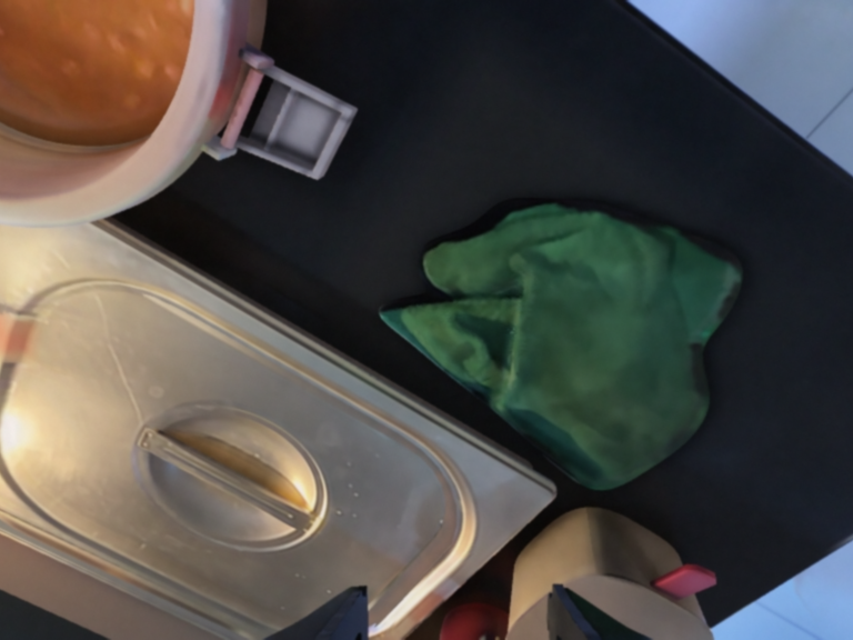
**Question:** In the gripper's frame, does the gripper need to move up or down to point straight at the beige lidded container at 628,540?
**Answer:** In gripper coordinates, pointing straight at the beige lidded container at 628,540 requires the gripper to move down.

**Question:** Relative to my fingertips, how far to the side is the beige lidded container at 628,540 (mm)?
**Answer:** Best guess: 103 millimetres to the right.

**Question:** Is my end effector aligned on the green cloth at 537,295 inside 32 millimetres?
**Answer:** Nope.

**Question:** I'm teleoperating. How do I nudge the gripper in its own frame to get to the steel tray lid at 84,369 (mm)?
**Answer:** It needs 226 millimetres to the left, 16 millimetres up and 192 millimetres forward.

